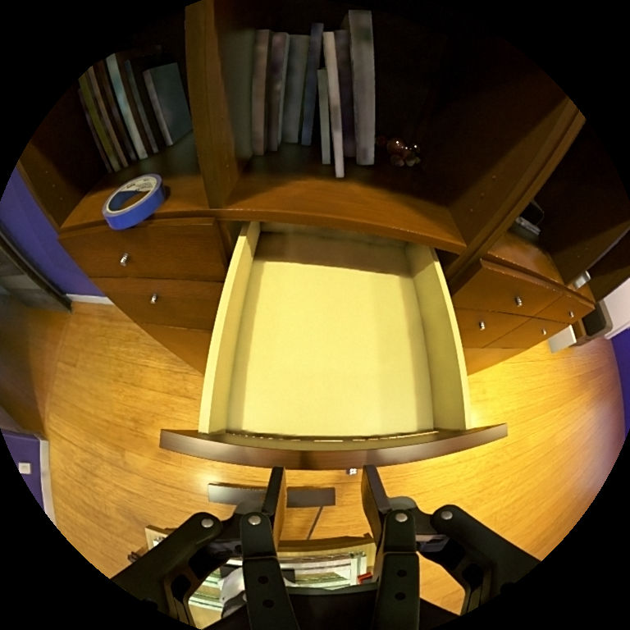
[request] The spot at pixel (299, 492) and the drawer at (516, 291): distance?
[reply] 113.8 centimeters
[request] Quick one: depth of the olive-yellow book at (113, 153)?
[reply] 24.5 centimeters
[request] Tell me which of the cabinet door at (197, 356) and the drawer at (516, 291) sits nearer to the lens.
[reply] The drawer
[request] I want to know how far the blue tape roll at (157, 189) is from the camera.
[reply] 22.0 centimeters
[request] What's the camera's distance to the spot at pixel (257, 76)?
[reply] 18.8 centimeters
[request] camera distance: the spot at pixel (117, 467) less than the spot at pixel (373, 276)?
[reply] Nope
